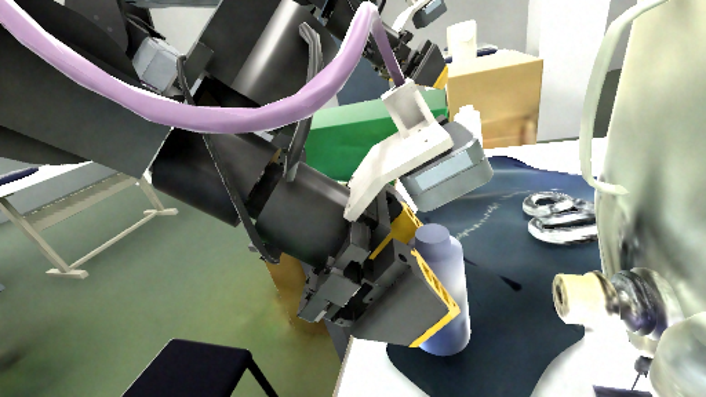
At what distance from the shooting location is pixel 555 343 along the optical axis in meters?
0.226

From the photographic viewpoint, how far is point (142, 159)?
4.47 inches

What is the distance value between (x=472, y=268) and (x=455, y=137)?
0.227 meters

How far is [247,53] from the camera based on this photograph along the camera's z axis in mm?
145

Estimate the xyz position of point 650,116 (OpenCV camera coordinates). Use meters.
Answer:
(0.109, -0.030, 0.101)

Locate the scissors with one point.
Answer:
(556, 236)

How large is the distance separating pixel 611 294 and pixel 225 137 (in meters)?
0.186

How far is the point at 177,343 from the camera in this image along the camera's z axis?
760mm

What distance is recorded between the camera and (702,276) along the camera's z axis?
8.6 centimetres

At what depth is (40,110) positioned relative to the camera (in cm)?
9.4

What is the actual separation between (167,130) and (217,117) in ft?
0.222

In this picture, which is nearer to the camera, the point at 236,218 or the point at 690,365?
the point at 690,365

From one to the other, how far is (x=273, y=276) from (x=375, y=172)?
42.35 inches

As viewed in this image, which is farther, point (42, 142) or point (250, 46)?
point (250, 46)

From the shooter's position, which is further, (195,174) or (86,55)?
(195,174)

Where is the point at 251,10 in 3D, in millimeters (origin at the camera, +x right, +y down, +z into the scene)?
(-52, -97, 141)

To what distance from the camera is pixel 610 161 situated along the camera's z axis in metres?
0.128

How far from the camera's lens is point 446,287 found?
18.1 centimetres
